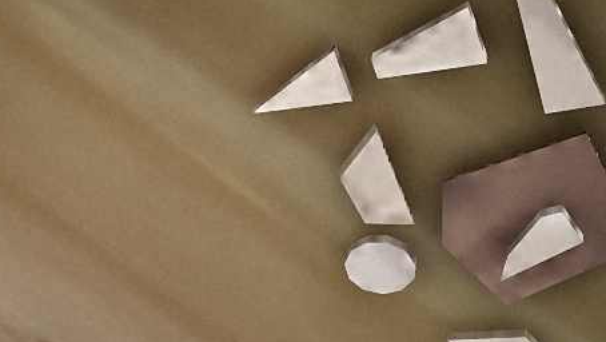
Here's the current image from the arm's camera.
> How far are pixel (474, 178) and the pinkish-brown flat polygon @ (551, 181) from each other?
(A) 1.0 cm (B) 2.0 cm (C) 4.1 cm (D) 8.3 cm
A
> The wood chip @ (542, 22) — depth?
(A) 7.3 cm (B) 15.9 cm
B
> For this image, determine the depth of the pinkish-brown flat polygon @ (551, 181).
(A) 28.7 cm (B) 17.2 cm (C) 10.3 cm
B
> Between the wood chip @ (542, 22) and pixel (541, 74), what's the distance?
0.7 cm
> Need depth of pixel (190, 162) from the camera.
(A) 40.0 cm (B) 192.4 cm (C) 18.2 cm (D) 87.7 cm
C
